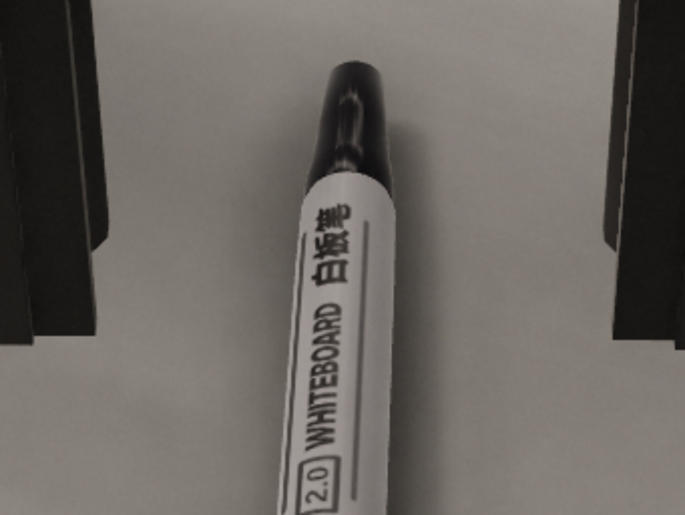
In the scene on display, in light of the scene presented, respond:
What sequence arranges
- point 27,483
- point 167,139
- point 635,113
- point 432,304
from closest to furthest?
point 635,113
point 27,483
point 432,304
point 167,139

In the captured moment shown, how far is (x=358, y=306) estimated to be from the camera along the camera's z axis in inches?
15.90

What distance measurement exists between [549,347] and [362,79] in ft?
0.20

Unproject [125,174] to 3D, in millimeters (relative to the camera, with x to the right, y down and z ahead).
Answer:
(-36, -14, 452)

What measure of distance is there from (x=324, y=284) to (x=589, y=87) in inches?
3.24

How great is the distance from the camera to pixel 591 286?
0.43m

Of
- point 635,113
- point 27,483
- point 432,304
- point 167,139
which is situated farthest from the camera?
point 167,139

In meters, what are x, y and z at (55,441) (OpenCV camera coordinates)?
(-0.042, 0.027, 0.404)

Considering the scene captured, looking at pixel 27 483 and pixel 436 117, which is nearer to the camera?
pixel 27 483

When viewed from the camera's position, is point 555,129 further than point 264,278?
Yes

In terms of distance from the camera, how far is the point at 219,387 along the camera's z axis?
41.3 cm

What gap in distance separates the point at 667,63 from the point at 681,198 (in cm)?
2.0

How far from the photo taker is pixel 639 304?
0.33 metres

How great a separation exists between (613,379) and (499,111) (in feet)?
0.22

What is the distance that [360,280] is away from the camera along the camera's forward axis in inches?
16.07

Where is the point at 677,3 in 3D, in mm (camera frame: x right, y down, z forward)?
(36, -27, 297)

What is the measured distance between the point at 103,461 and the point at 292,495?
3.7cm

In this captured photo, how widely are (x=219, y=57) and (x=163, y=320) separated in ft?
0.23

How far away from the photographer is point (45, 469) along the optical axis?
1.311 ft

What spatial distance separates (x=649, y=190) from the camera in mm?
315

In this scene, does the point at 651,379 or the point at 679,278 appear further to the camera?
the point at 651,379

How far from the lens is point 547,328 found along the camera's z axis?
422 millimetres

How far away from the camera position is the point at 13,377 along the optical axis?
41.5cm
